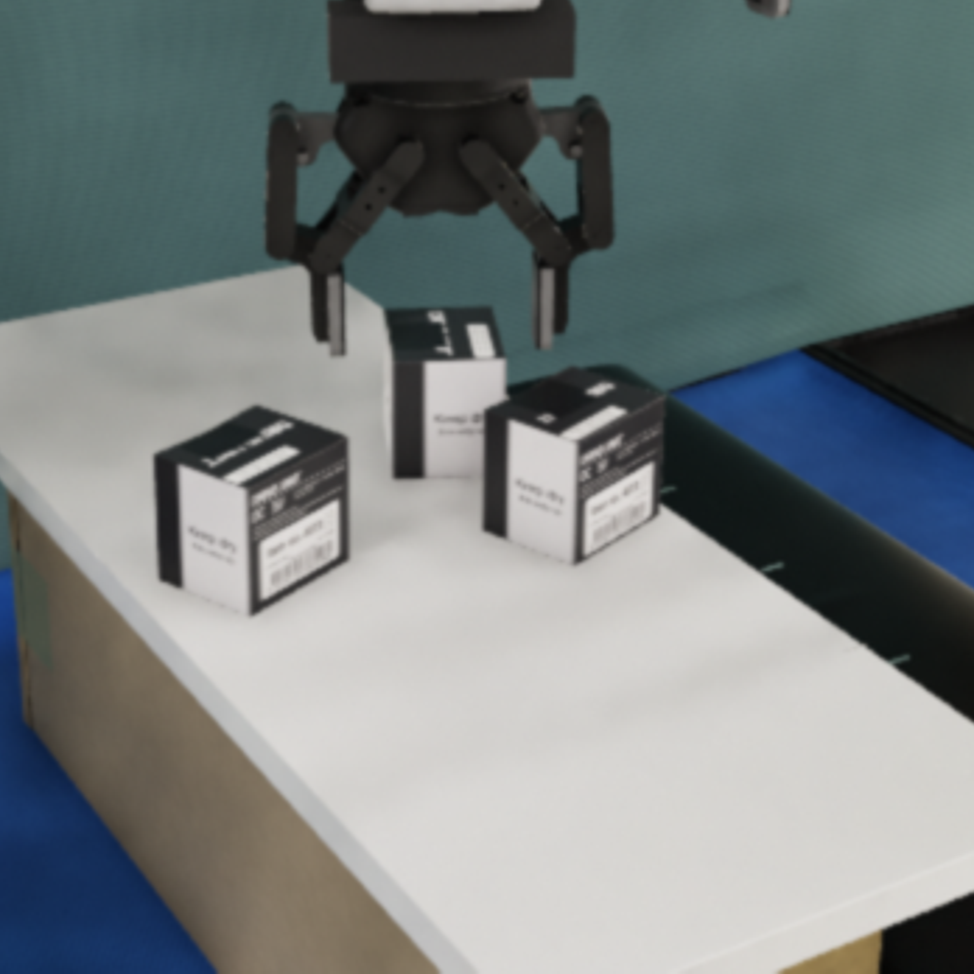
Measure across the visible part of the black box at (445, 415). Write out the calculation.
Real size: about 7.6 cm
Opposite edges: (445, 307), (445, 478)
Apparent size = 478 - 307 = 171 px
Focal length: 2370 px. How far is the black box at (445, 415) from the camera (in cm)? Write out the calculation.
Depth = focal length * real size / apparent size = 2370 * 7.6 / 171 = 105.3 cm
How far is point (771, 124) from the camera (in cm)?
151.2
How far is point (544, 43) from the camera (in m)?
0.87
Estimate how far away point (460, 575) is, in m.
0.91
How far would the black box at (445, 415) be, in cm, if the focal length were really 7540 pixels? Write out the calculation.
Depth = focal length * real size / apparent size = 7540 * 7.6 / 171 = 335.1 cm
